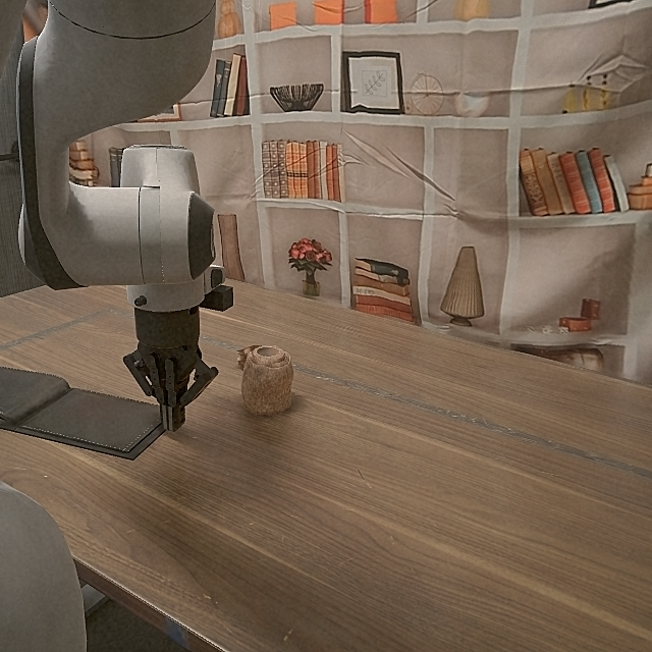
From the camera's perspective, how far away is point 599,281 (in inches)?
39.70

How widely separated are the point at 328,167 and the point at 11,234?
71.56 inches

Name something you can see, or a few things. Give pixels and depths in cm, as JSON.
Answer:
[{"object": "dark folding folio", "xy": [69, 418], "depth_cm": 85.8}, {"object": "brown wrap roll", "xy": [274, 381], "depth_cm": 86.9}]

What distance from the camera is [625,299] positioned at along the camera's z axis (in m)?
1.018

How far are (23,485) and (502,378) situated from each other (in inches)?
26.91

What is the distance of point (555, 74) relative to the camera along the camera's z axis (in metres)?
0.945

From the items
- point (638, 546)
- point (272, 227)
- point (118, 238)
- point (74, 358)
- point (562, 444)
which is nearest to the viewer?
point (118, 238)

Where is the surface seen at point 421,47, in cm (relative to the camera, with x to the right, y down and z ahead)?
(15.3, -44.7, 104.9)

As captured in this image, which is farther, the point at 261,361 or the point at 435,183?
the point at 435,183

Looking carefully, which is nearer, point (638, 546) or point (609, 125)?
point (638, 546)

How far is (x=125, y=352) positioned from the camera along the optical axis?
1.063 m

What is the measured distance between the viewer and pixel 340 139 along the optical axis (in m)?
1.171

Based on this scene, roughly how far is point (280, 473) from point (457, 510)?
20.7cm

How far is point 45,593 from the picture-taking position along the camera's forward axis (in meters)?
0.122

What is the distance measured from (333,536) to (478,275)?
599 mm

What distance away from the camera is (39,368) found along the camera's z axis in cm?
100.3

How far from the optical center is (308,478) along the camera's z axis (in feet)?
2.497

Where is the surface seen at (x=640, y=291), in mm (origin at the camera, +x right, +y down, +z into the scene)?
(484, -53, 1008)
